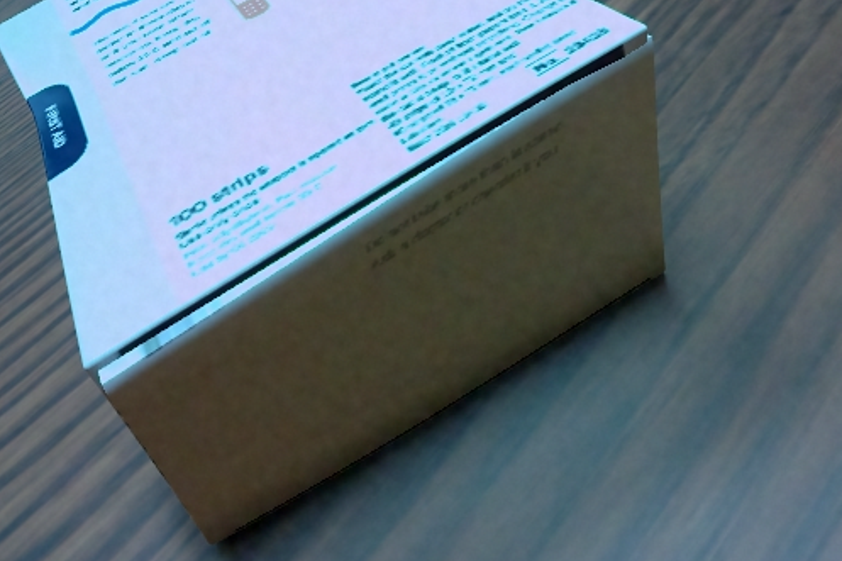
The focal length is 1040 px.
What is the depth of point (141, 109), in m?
0.154
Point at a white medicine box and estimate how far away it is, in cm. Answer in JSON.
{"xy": [505, 138], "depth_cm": 12.8}
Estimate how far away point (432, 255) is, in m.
0.132
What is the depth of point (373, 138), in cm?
13.1
